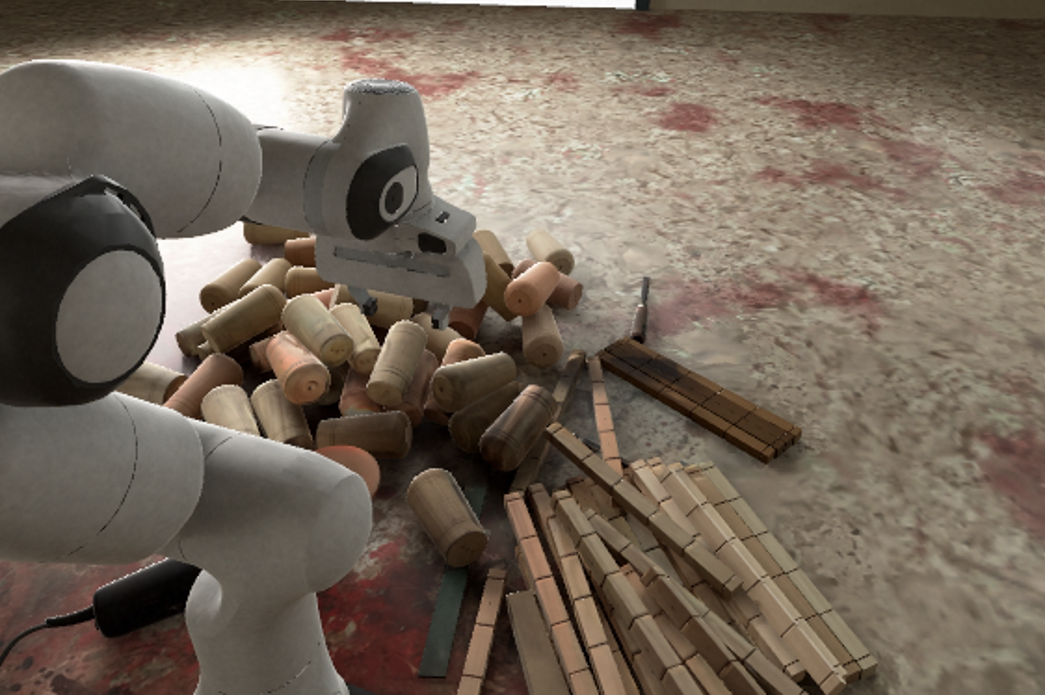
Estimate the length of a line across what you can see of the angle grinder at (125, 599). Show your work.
Real size: about 6.1 cm
Opposite edges: (117, 580), (138, 629)
Size in pixels = sqrt((138 - 117)^2 + (629 - 580)^2) = 53 px
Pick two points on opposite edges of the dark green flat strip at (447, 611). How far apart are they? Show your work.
Real size: about 14.3 cm
Opposite edges: (431, 677), (458, 567)
Size in pixels = sqrt((458 - 431)^2 + (677 - 567)^2) = 113 px
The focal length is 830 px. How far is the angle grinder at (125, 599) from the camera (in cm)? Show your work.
Distance from the camera = focal length * real size / size in pixels = 830 * 6.1 / 53 = 95.5 cm
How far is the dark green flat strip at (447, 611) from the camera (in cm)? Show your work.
Distance from the camera = focal length * real size / size in pixels = 830 * 14.3 / 113 = 105.0 cm
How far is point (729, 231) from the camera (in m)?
1.84
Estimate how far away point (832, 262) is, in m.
1.74
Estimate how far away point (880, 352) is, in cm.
147.6
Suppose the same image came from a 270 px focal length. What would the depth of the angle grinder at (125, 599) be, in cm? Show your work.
Distance from the camera = focal length * real size / size in pixels = 270 * 6.1 / 53 = 31.1 cm
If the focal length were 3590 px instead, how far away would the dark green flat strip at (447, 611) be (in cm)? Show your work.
Distance from the camera = focal length * real size / size in pixels = 3590 * 14.3 / 113 = 454.3 cm
